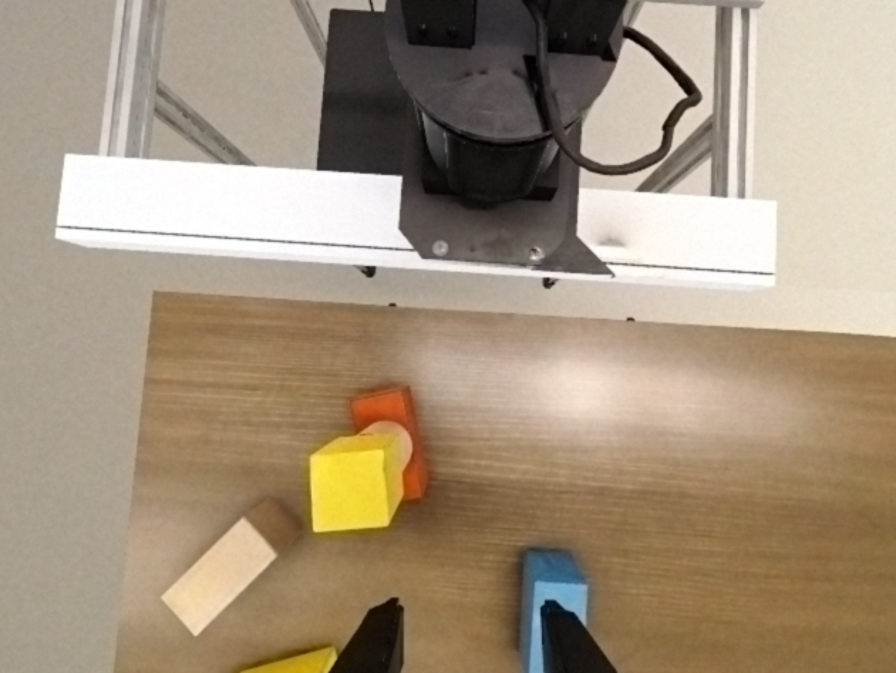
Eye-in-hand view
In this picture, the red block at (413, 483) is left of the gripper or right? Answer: left
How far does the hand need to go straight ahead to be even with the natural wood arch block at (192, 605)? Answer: around 5.8 cm
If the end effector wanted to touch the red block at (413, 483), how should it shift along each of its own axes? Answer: left by 3.2 cm / up by 3.3 cm / forward by 5.7 cm
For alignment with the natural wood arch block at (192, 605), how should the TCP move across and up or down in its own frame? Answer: left by 15.2 cm / down by 3.2 cm
